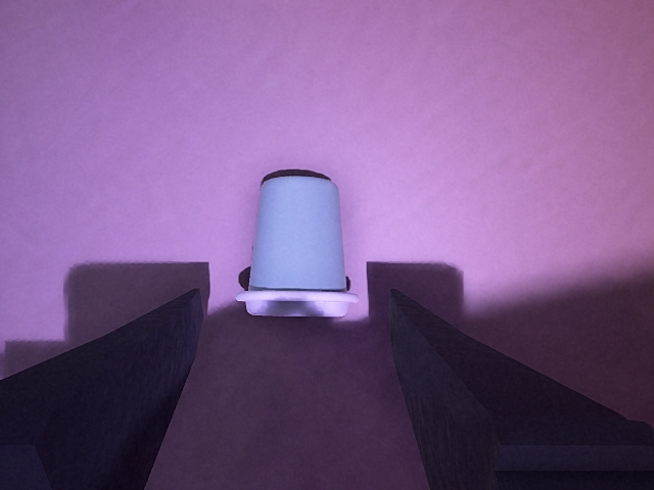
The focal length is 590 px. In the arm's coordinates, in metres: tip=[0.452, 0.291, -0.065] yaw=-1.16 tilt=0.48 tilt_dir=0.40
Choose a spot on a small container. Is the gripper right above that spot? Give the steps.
Small container: pixel (301, 235)
Going straight down, the gripper lands at: (299, 283)
Gap right in the picture ~ 0.002 m
Gap up in the picture ~ 0.019 m
Picture right, in the arm's axes = (cos(yaw), sin(yaw)) = (cos(-1.16), sin(-1.16)) = (0.399, -0.917)
Picture up, in the arm's axes = (-sin(yaw), cos(yaw)) = (0.917, 0.399)
Move = gap right * picture right + gap up * picture up = 0.002 * (0.399, -0.917) + 0.019 * (0.917, 0.399) = (0.018, 0.006) m
Target = tip + move = (0.452, 0.291) + (0.018, 0.006) = (0.470, 0.297) m
Length of the move = sqrt(0.018**2 + 0.006**2) = 0.019 m
Lined up (within 0.02 m)? 0.019 < 0.02, so yes
